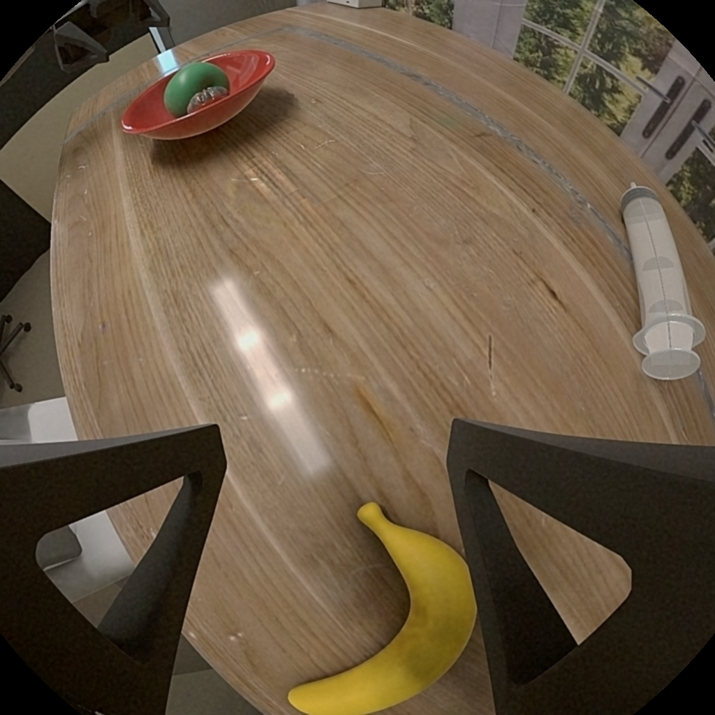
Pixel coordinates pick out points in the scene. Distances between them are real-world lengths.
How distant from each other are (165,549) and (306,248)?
0.185 m

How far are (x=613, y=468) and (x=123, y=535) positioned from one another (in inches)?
9.75

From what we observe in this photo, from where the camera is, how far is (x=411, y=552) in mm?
128

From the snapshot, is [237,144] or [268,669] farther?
[237,144]

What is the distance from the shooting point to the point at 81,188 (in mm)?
228

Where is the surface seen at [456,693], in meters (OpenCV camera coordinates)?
(0.069, 0.234, 0.117)

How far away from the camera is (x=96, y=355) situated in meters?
0.177

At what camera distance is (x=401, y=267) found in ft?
0.630

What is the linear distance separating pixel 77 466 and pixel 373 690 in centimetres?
18.2

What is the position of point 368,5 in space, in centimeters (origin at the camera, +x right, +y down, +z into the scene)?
(2.4, -79.3, 37.4)

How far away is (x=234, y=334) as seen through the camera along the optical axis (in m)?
0.180

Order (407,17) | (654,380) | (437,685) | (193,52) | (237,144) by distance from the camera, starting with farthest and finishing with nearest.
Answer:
(407,17) > (193,52) > (237,144) > (654,380) > (437,685)

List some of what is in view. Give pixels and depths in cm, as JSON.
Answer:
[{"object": "syringe", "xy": [643, 212], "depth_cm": 17.1}, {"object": "yellow banana", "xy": [441, 602], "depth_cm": 11.1}, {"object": "red bowl", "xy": [153, 112], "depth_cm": 21.0}]

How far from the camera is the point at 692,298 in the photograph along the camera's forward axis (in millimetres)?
195

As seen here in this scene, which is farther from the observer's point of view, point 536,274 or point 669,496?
point 536,274

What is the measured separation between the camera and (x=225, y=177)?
0.708 feet

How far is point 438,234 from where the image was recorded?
199 mm

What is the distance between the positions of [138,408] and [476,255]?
250 mm
